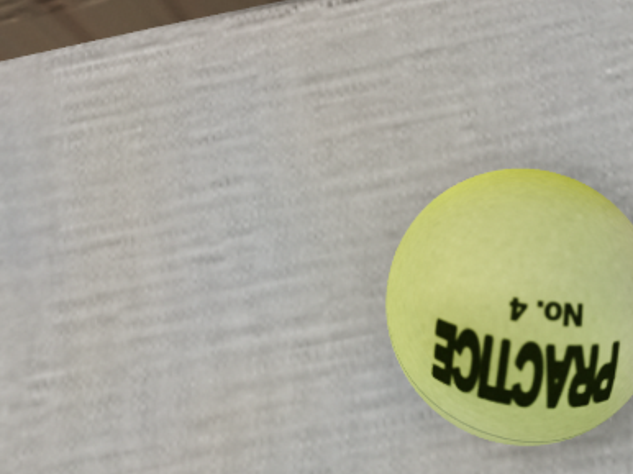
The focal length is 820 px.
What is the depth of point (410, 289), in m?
0.18
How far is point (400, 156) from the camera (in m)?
0.25
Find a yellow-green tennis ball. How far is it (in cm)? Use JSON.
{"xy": [509, 276], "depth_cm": 17.1}
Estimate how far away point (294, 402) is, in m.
0.23
